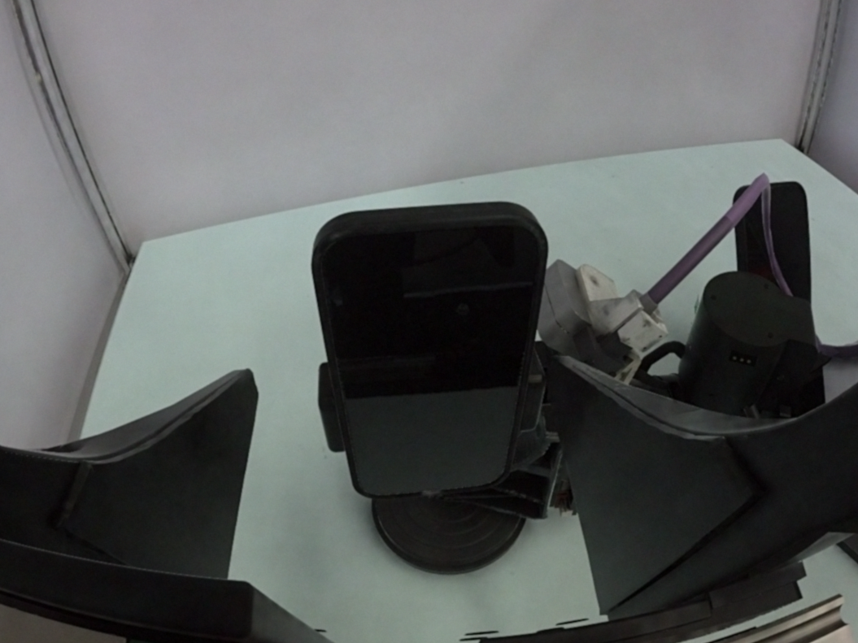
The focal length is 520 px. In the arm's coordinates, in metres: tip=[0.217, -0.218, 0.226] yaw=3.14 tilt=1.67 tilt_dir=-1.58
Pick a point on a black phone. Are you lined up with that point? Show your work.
Black phone: at (450, 361)
Where the gripper would land if it went straight down: (438, 601)
Gap right in the picture ≈ 0.016 m
Gap up in the picture ≈ 0.030 m
Picture right, in the arm's axes = (cos(yaw), sin(yaw)) = (cos(3.14), sin(3.14)) = (-1.000, 0.002)
Picture up, in the arm's axes = (-sin(yaw), cos(yaw)) = (-0.002, -1.000)
Move = gap right · picture right + gap up · picture up = 0.016 · (-1.000, 0.002) + 0.030 · (-0.002, -1.000) = (-0.016, -0.030) m
New position = tip + move = (0.217, -0.218) + (-0.016, -0.030) = (0.201, -0.248) m
Length of the move = √((-0.016)² + (-0.030)²) = 0.034 m
Lined up (within 0.02 m)? 0.034 ≥ 0.02, so no
